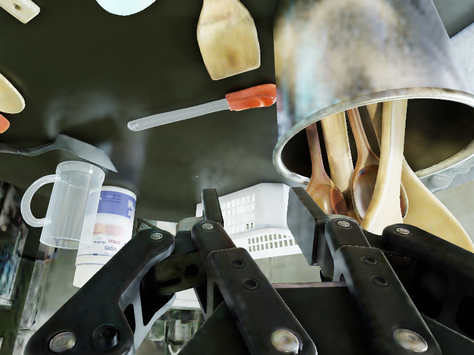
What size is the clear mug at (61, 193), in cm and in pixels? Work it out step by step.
Real span ≈ 16.8 cm
Edges: (51, 246), (68, 160)
Span in the image = √((68 − 51)² + (246 − 160)²) = 88 px
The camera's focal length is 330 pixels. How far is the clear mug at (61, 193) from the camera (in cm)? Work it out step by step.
Distance = focal length × real span / span in the image = 330 × 16.8 / 88 = 63.0 cm
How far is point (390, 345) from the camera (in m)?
0.065
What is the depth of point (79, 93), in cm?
44.9
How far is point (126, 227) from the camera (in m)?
0.721
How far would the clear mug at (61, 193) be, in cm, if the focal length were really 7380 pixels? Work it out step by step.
Distance = focal length × real span / span in the image = 7380 × 16.8 / 88 = 1408.9 cm
